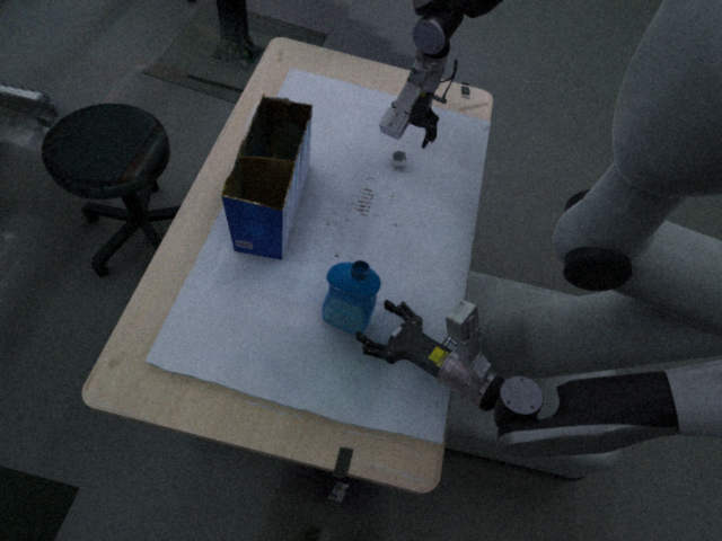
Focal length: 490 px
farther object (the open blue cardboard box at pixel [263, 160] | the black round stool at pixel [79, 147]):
the black round stool
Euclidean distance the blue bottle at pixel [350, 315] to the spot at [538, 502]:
98.2 centimetres
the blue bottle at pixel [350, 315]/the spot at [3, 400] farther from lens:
the spot at [3, 400]
